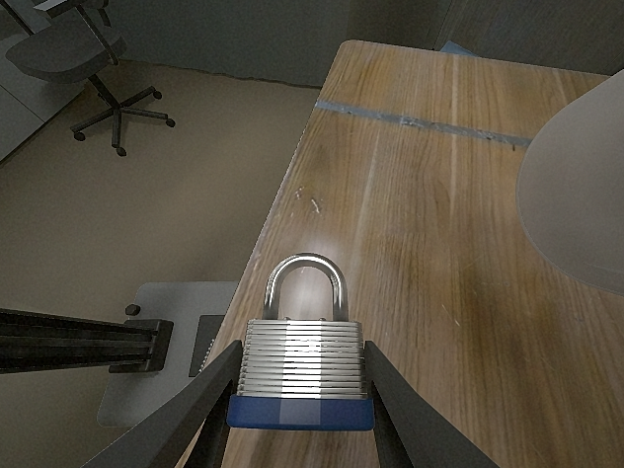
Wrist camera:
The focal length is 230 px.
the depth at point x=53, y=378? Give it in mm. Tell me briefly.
In camera coordinates, point x=53, y=378 has a depth of 950 millimetres.
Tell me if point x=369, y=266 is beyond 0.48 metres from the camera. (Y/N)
N
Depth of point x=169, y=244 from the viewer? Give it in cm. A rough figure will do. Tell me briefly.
The distance from the camera to point x=169, y=244 is 122 centimetres.
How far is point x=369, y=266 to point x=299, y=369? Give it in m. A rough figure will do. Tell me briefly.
Going straight from point x=369, y=266 to point x=299, y=369 covers 0.18 metres.
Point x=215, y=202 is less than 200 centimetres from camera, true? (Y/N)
Y
